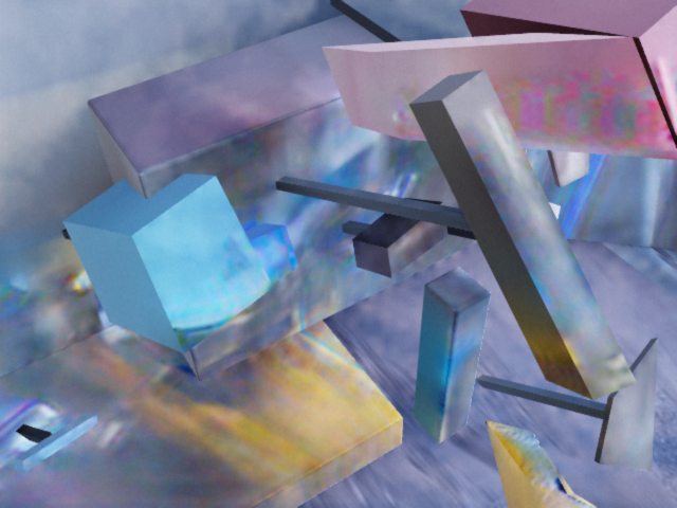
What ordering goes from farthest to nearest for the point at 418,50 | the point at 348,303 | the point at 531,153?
the point at 531,153 > the point at 348,303 > the point at 418,50

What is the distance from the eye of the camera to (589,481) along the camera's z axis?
0.662 m

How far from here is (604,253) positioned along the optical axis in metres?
0.868

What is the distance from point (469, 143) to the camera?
0.422 metres

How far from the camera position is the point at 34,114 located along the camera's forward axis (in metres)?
0.582

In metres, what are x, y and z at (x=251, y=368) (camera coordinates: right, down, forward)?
(-0.085, 0.112, 0.712)

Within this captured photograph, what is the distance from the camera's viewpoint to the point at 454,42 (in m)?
0.461

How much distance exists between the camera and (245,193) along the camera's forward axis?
1.936ft

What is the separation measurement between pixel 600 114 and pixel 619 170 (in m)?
0.418

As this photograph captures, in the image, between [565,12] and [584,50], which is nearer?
[584,50]

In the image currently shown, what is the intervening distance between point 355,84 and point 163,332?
9.00 inches

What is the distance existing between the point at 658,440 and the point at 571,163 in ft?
0.924

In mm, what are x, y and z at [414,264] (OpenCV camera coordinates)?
(81, 11, 780)

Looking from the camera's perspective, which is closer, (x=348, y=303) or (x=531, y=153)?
(x=348, y=303)

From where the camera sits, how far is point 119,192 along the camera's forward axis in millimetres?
575

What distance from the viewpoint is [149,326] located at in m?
0.548

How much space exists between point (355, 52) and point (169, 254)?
0.192m

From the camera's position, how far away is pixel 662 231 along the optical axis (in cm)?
85.3

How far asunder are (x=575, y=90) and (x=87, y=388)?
1.715 ft

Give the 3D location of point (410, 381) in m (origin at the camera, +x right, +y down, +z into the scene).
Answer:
(0.074, 0.131, 0.748)

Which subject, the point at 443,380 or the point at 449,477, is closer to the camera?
the point at 443,380

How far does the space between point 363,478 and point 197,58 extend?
40.5 cm

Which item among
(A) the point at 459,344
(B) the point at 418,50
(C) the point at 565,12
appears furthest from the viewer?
(A) the point at 459,344
